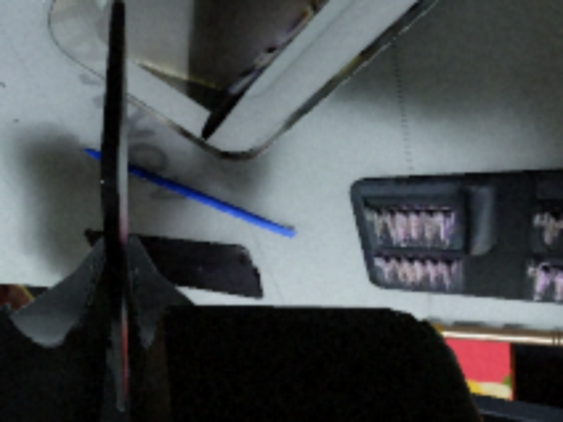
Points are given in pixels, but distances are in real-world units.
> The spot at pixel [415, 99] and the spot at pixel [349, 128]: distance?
~1.3 inches
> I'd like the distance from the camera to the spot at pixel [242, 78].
~8.5 inches
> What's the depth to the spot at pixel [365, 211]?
~11.9 inches
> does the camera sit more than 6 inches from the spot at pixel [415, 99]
Yes
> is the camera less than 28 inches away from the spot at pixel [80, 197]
Yes
